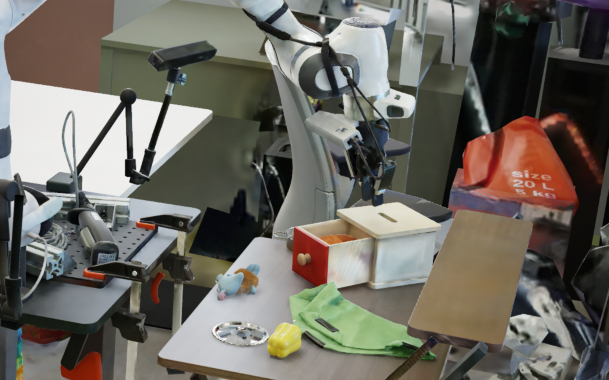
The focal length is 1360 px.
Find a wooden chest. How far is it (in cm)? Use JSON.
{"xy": [400, 231], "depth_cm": 255.9}
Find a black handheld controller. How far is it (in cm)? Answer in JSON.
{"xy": [91, 234], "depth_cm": 234.2}
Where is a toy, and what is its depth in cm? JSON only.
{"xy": [228, 287], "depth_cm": 246.1}
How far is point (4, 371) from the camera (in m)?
3.121
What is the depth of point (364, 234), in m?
2.607
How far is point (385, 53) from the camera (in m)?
2.450
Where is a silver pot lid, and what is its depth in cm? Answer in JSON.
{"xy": [238, 328], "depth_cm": 230.8}
